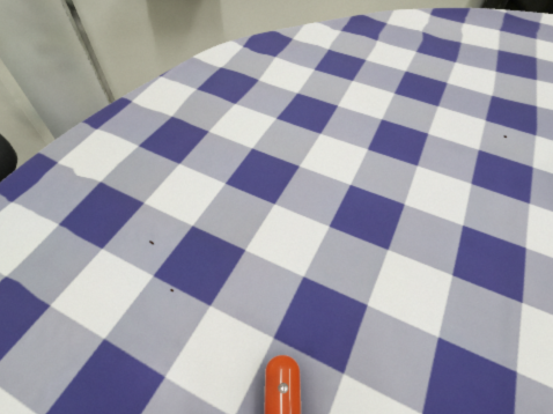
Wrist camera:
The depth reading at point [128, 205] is 24.0cm.
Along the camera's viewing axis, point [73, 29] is 109.4cm out.
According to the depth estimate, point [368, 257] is 21.1cm from the camera.
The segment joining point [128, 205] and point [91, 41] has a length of 116.0cm.
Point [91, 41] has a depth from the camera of 115.7cm.
